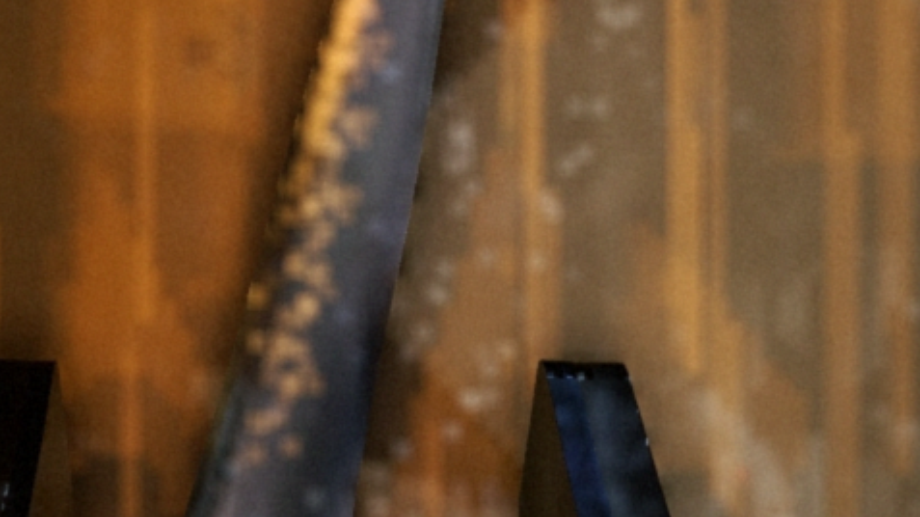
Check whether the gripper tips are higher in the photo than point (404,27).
No.
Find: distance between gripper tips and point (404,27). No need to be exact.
It's 4cm.
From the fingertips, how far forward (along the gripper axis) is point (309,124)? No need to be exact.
About 1cm along the axis.
